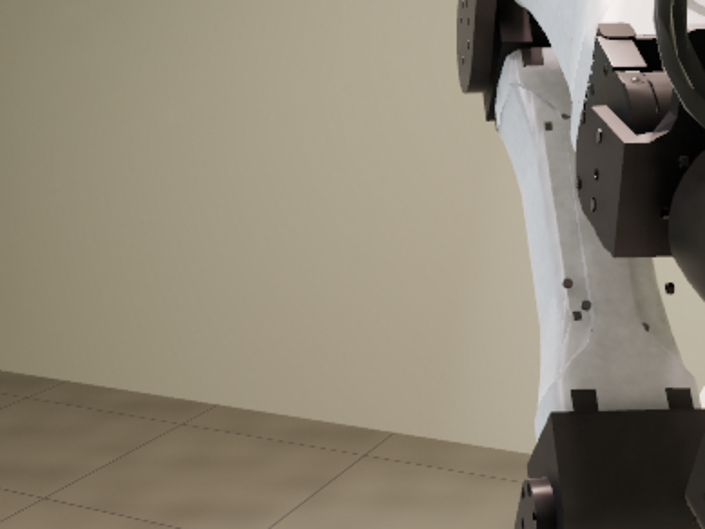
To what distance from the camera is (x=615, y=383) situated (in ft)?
1.528

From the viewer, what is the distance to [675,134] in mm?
320

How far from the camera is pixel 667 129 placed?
320 mm

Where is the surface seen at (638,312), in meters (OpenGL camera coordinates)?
(0.122, -0.021, -0.484)

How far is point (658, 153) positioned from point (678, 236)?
1.10 inches

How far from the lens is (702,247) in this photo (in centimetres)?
29.0

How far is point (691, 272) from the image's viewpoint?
0.990 ft

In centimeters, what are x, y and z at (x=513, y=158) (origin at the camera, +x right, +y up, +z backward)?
(8.1, 5.3, -57.2)

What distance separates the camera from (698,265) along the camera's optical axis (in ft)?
0.960

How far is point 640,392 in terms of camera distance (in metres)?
0.464

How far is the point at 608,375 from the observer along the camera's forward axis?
467mm

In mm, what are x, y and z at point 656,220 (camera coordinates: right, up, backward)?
(88, 13, -330)

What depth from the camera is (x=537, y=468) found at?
0.484 meters
